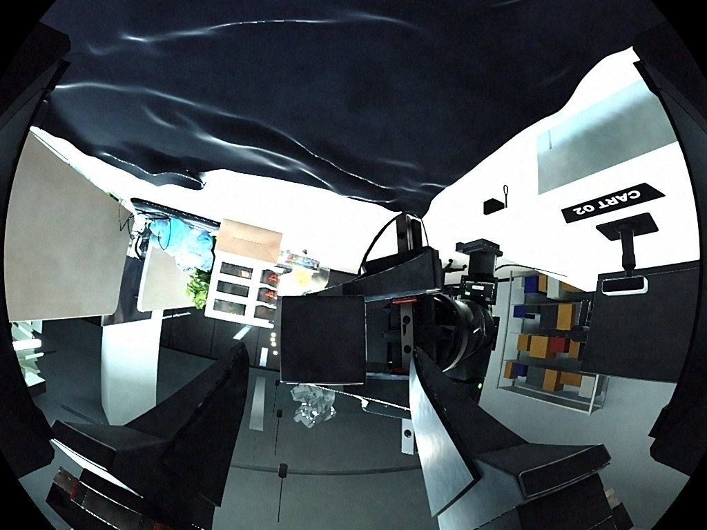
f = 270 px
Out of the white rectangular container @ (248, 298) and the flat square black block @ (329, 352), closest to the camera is the flat square black block.
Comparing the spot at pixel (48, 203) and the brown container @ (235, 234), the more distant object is the brown container @ (235, 234).
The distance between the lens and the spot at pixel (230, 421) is 8 centimeters.
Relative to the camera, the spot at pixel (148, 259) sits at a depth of 85 centimeters.
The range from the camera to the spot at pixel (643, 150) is 24 centimeters.
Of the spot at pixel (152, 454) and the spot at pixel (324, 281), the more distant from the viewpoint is the spot at pixel (324, 281).
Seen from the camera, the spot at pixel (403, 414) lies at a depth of 15 centimeters.
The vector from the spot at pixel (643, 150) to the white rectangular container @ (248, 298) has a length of 96 centimeters.
